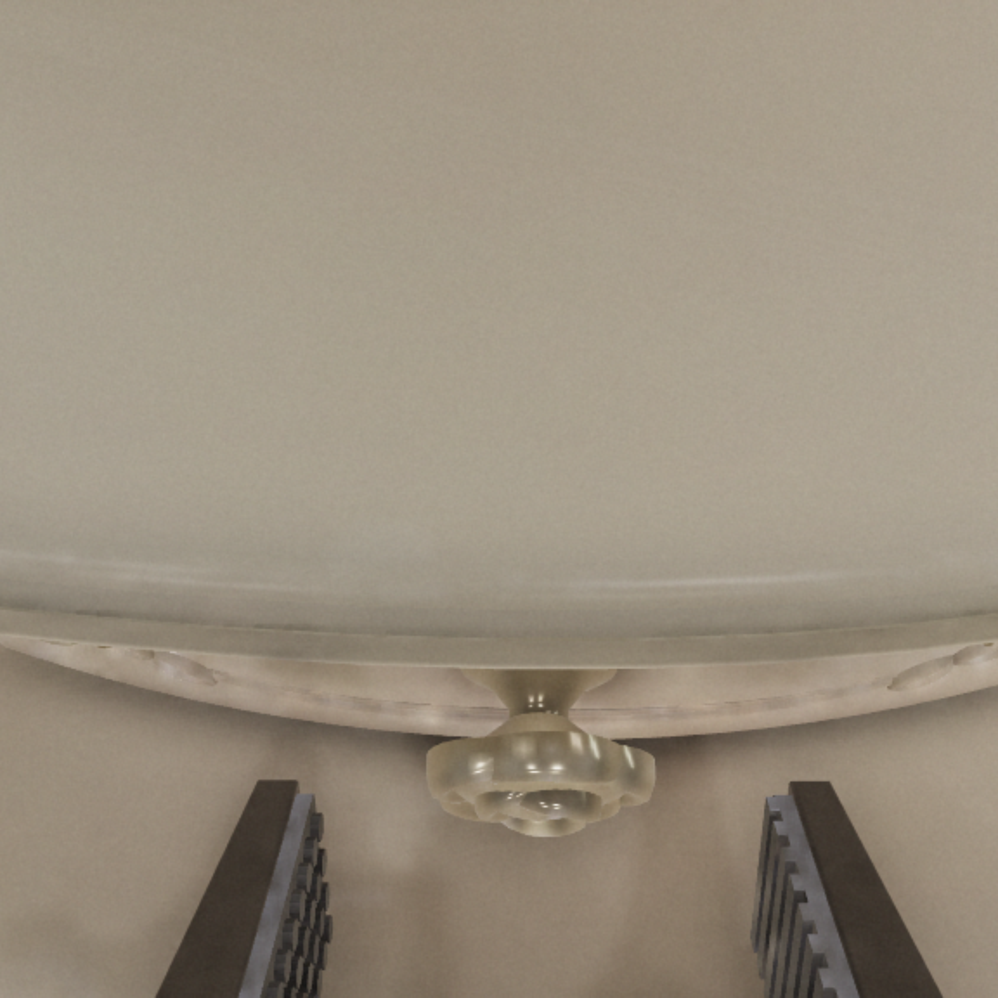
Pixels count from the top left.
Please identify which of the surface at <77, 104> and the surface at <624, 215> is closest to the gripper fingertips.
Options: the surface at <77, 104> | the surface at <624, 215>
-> the surface at <624, 215>
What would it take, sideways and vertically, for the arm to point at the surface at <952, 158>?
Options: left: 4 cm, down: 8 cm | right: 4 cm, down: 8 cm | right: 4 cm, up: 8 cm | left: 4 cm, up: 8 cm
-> right: 4 cm, up: 8 cm
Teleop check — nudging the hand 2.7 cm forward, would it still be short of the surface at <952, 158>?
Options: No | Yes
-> No
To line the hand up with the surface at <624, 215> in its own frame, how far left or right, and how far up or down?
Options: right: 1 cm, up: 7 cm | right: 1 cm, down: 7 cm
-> right: 1 cm, up: 7 cm
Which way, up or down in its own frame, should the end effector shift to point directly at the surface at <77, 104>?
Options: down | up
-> up
